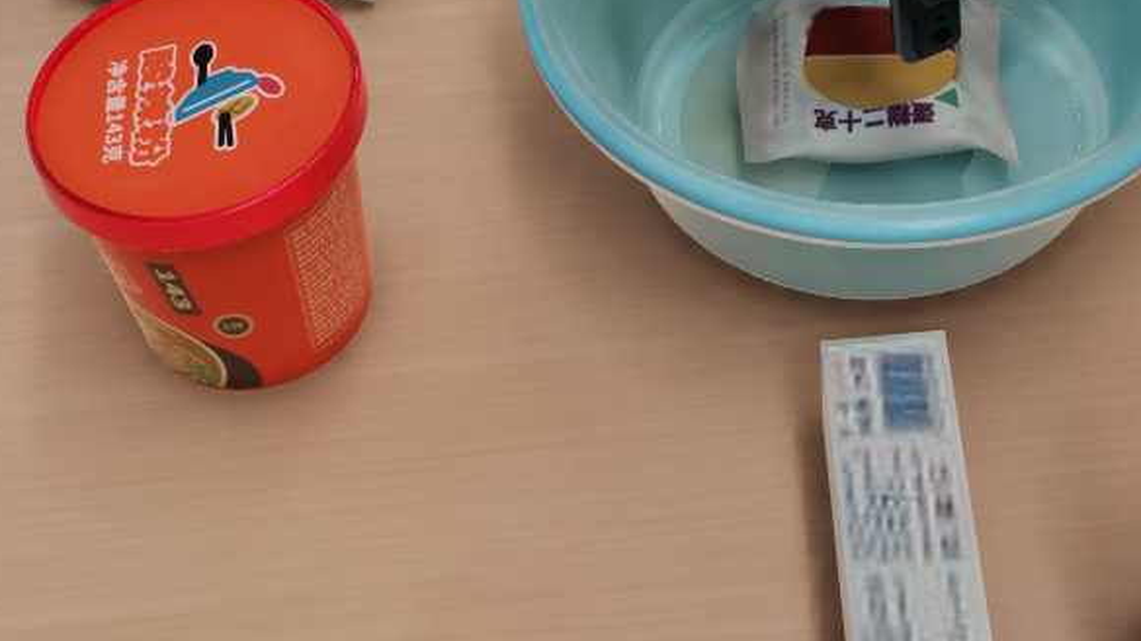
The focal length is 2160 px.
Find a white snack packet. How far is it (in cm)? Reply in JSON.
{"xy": [845, 71], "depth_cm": 80.0}
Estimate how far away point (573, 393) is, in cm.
75.1
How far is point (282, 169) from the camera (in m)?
0.69
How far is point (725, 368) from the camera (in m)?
0.75
